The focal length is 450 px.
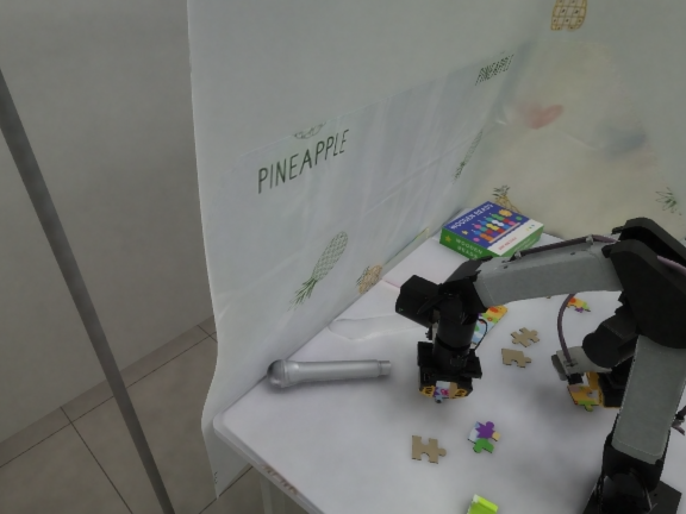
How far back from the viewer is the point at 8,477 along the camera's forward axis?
4.635 feet

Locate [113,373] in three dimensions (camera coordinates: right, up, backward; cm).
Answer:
(-37.8, -19.1, -72.3)

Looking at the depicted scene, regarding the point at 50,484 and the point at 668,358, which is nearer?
the point at 668,358

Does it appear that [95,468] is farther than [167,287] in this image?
No

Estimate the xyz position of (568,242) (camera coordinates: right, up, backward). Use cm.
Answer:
(27.2, 1.8, -56.2)

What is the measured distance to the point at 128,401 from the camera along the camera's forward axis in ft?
2.54

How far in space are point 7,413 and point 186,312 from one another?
70.5cm

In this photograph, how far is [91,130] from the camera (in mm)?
1319

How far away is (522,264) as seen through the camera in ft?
1.96

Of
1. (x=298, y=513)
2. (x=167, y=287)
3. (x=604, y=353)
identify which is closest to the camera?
(x=604, y=353)

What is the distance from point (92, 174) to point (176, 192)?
314 mm

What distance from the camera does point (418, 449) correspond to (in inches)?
30.16

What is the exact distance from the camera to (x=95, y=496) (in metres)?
1.38

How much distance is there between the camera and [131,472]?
144.8cm

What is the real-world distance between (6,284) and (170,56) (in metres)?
0.87

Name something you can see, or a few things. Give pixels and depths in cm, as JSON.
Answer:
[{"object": "silver tapered cylinder", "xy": [282, 377], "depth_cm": 82.5}]

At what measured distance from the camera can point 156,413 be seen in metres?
1.63

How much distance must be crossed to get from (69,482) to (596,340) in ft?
5.15
